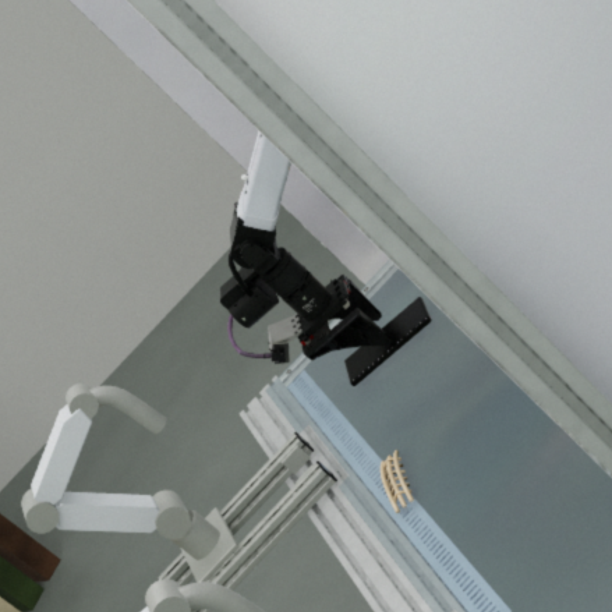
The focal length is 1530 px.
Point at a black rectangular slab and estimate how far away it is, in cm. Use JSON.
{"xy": [409, 325], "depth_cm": 229.6}
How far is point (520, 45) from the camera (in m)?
1.15
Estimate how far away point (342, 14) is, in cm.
110.2
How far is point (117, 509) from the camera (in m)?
2.16
